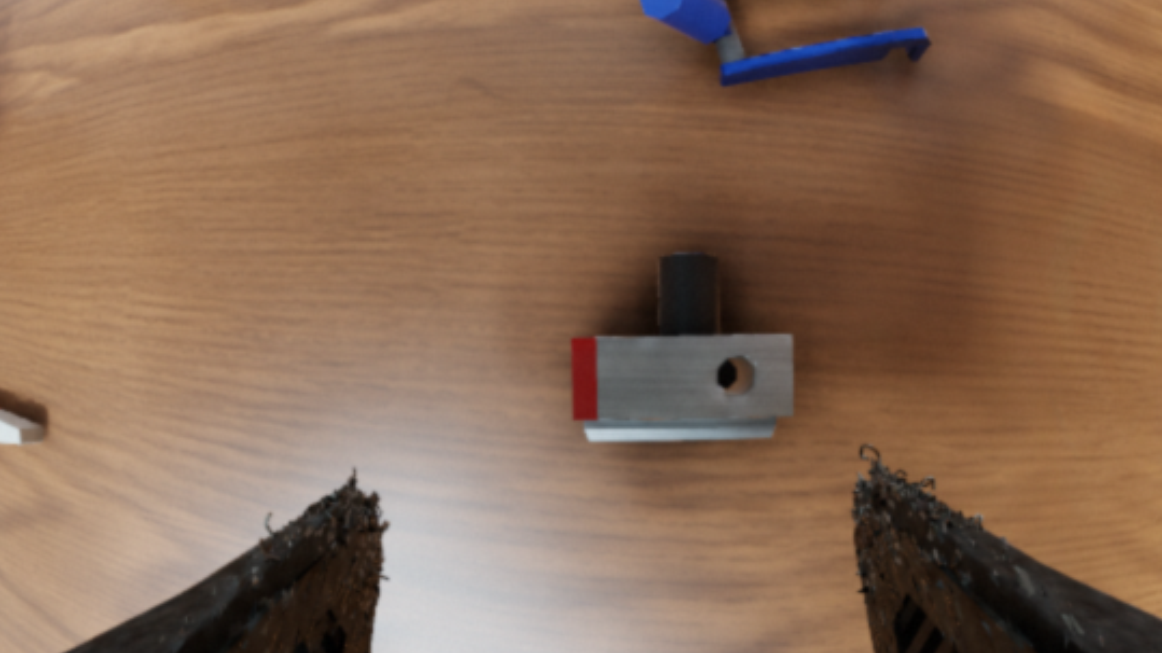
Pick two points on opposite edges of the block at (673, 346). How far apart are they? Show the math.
Physical span ≈ 4.8 cm
Opposite edges: (571, 346), (792, 346)
Span in pixels = 792 - 571 = 221 px
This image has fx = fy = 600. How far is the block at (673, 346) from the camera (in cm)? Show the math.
Depth = focal length · physical span / span in pixels = 600 · 4.8 / 221 = 13.0 cm
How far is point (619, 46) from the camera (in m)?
0.156
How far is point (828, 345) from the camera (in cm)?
15.1
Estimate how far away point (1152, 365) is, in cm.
14.4
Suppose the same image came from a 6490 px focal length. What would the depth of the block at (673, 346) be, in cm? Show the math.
Depth = focal length · physical span / span in pixels = 6490 · 4.8 / 221 = 141.0 cm
